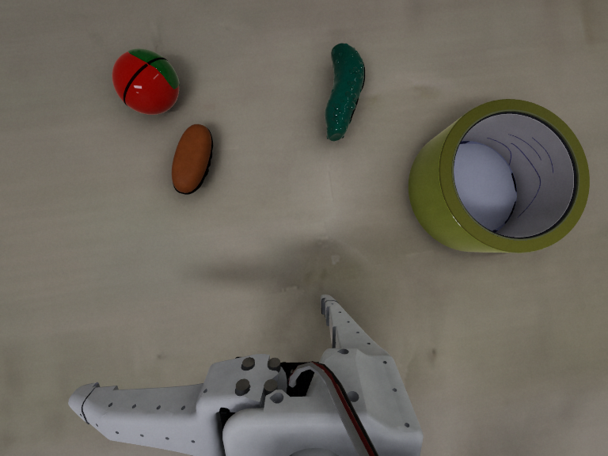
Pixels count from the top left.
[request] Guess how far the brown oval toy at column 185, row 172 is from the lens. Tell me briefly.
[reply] Close to 182 mm.
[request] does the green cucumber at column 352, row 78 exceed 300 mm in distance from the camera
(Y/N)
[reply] N.
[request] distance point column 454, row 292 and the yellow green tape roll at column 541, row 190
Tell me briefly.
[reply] Around 95 mm, point to point.
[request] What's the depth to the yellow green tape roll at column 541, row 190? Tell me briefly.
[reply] 194 mm.
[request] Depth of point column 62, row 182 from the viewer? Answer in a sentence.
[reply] Its depth is about 199 mm.
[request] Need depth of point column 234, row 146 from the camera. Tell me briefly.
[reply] 208 mm, roughly.
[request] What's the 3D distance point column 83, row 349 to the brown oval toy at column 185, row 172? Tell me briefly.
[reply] Straight line: 146 mm.
